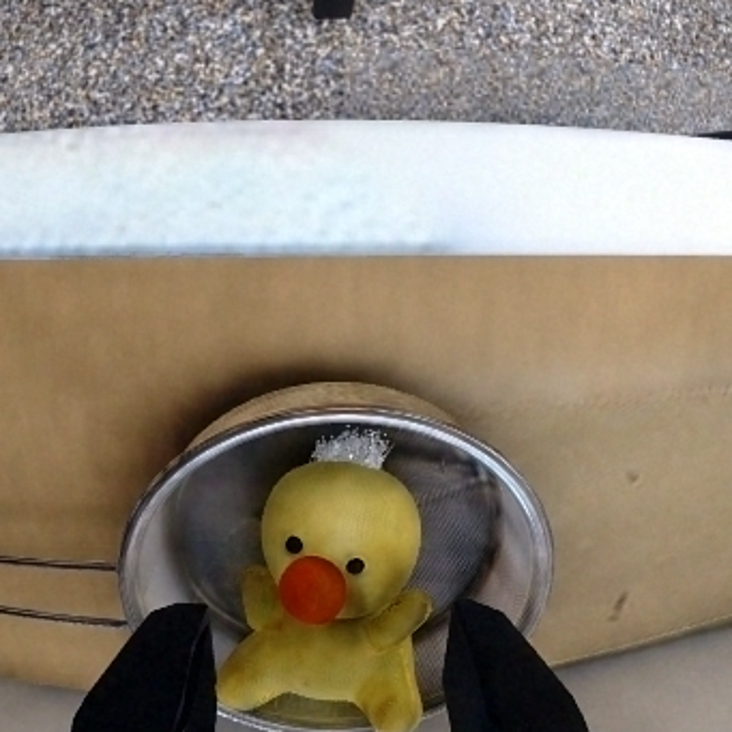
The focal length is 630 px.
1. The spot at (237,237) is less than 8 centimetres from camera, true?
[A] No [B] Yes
B
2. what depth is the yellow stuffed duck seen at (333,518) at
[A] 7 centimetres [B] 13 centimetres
B
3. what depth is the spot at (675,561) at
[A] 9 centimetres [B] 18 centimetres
B
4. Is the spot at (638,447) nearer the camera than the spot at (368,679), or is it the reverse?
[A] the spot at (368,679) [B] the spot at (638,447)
A
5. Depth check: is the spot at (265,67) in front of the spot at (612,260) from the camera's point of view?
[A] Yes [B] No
B
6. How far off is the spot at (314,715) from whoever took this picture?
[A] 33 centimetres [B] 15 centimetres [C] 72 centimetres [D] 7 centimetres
B
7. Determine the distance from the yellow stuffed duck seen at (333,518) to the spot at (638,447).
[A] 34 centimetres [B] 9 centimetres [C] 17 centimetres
B
